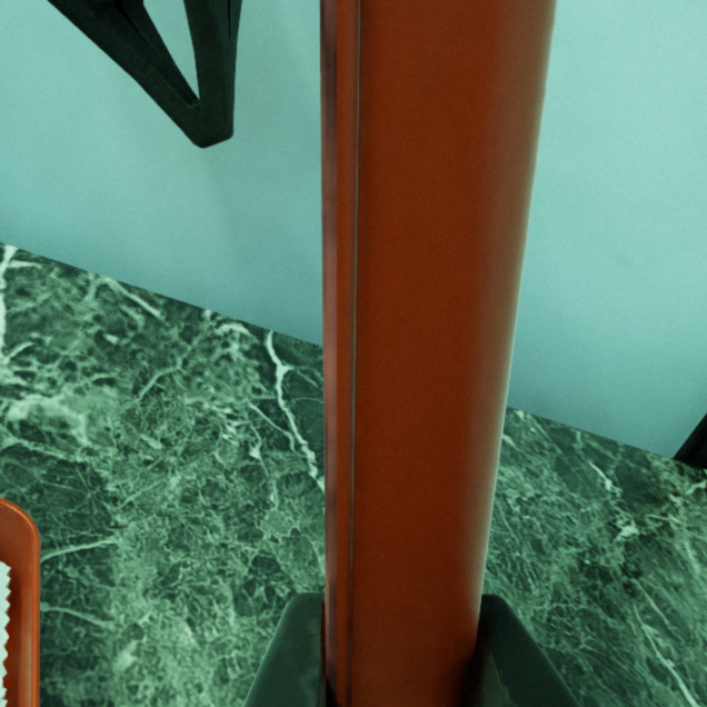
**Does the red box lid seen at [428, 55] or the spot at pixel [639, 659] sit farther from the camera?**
spot at pixel [639, 659]

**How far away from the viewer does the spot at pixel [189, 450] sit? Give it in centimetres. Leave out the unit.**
44.9

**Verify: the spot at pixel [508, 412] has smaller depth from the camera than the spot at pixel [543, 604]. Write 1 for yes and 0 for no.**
0

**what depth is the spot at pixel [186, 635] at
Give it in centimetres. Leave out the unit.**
35.6

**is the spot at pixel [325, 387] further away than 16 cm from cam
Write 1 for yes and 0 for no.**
0

